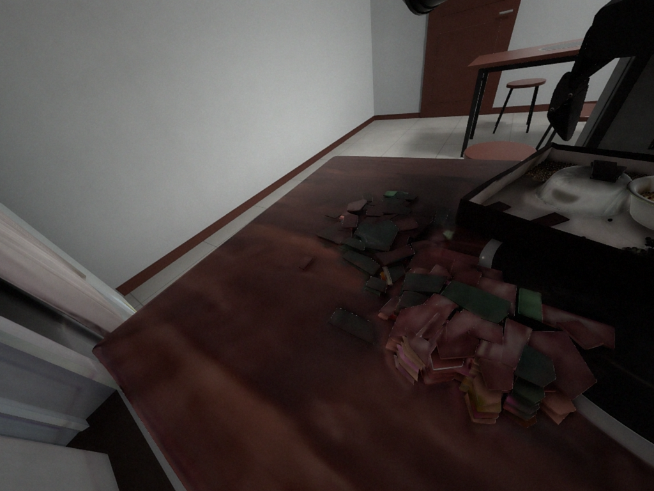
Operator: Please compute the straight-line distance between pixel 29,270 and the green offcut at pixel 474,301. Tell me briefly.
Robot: Looks like 20.4in.
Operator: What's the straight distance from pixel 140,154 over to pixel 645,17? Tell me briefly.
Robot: About 77.4in.
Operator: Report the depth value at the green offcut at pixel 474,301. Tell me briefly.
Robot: Somewhere near 9.1in.
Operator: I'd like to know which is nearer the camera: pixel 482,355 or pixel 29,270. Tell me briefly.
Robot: Pixel 482,355.
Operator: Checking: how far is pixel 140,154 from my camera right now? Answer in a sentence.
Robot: It's about 55.6in away.
